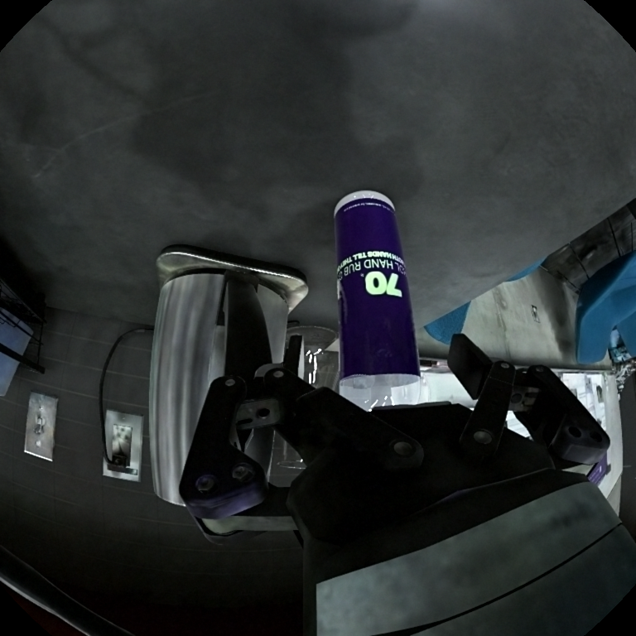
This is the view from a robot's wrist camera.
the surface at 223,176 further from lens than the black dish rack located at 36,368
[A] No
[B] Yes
[A] No
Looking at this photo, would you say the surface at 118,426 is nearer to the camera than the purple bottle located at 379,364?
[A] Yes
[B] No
[B] No
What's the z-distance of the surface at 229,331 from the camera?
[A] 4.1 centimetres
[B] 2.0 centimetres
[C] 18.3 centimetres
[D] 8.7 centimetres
[C] 18.3 centimetres
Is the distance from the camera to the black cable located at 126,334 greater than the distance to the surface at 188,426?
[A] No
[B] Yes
[B] Yes
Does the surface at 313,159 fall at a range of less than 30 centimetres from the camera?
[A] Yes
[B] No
[A] Yes
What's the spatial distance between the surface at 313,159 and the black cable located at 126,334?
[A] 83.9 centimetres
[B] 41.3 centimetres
[B] 41.3 centimetres
